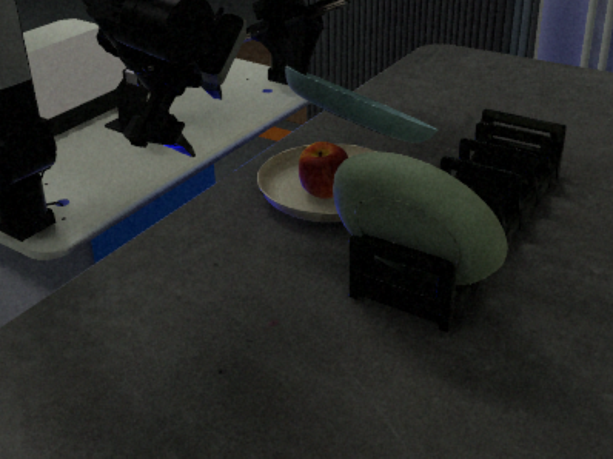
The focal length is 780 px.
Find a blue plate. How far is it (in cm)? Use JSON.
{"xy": [402, 122], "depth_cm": 84.9}
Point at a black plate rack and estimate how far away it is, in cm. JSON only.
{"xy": [512, 168], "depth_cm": 110.0}
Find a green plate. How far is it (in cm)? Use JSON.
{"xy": [455, 225], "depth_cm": 74.3}
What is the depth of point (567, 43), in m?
2.149
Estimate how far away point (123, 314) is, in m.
0.850
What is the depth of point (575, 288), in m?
0.867
